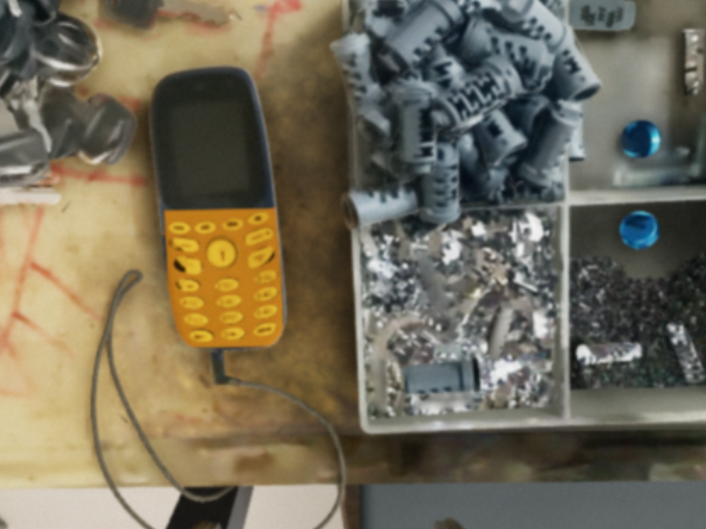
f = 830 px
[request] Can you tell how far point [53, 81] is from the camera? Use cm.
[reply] 34.7 cm
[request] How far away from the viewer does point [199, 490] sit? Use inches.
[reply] 30.4 in
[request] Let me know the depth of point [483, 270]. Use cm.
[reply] 34.1 cm
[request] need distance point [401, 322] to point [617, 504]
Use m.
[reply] 0.448 m
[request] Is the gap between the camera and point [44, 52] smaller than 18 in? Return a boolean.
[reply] True
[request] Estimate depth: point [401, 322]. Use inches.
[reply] 13.5 in
